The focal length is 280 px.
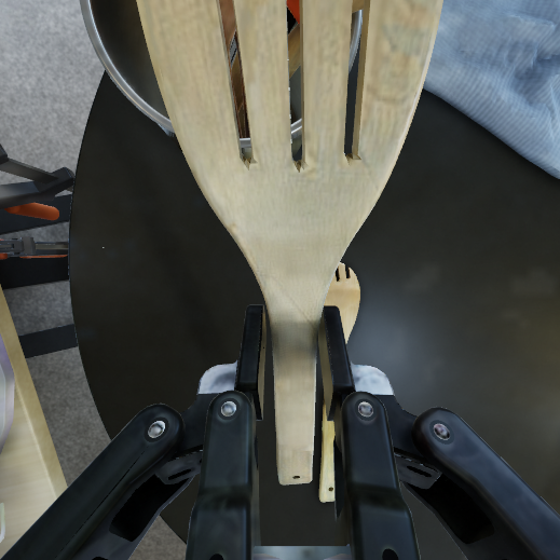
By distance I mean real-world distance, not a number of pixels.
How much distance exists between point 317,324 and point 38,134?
4.249 feet

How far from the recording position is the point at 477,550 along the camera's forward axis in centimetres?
6.6

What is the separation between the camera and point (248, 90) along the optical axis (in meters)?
0.064

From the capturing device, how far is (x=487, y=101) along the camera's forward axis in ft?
1.002

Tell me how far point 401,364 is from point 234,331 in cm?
21.3

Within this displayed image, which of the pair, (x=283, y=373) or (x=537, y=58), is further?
(x=537, y=58)

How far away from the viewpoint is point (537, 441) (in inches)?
14.98

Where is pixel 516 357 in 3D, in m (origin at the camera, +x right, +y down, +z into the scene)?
(0.313, 0.103, 0.364)

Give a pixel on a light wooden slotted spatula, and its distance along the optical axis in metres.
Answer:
(271, 222), 0.081 metres

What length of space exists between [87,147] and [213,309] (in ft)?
0.693

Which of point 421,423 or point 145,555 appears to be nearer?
point 421,423

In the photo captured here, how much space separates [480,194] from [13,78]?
1391 mm

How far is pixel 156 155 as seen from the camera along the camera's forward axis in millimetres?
298

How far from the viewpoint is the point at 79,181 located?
0.964 feet

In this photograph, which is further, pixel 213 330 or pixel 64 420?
pixel 64 420

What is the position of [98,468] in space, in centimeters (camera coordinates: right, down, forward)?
(-4.1, 4.3, 6.5)

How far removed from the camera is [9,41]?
92.4 cm

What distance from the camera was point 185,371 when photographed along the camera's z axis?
0.325m
